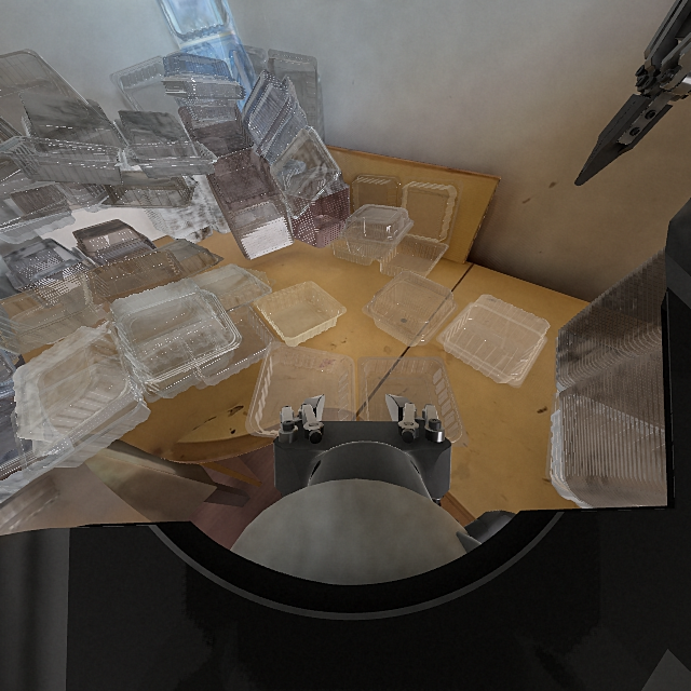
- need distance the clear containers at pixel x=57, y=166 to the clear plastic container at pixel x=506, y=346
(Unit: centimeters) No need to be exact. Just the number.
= 56
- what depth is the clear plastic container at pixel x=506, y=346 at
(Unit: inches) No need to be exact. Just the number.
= 10
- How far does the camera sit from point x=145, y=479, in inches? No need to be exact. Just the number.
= 15
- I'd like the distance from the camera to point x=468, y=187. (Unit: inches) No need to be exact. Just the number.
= 14
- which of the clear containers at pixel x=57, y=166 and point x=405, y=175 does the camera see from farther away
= point x=405, y=175
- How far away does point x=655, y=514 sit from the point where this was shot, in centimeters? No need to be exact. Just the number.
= 1
